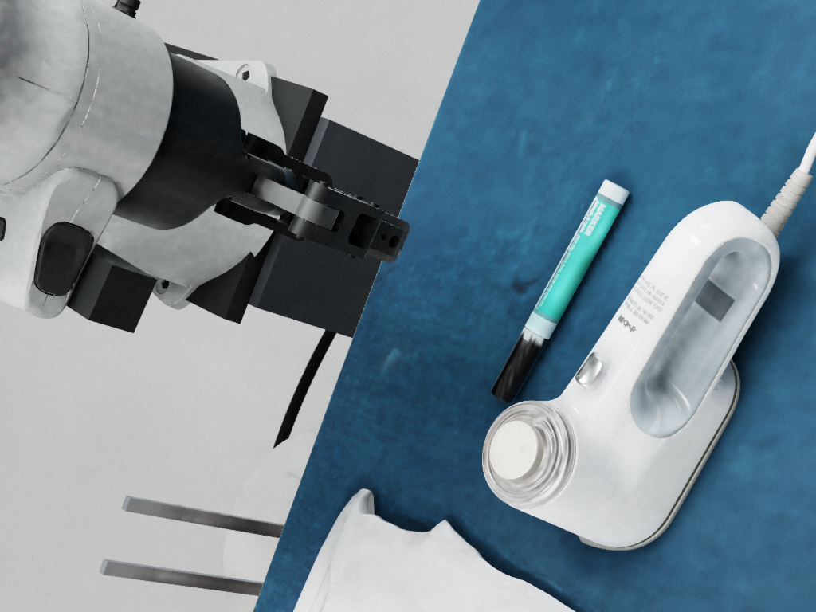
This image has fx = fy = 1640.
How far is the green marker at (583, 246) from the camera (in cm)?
94.5
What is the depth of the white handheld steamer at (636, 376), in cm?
82.7
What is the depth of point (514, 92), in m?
1.029
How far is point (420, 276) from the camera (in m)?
1.045
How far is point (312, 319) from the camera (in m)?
1.181
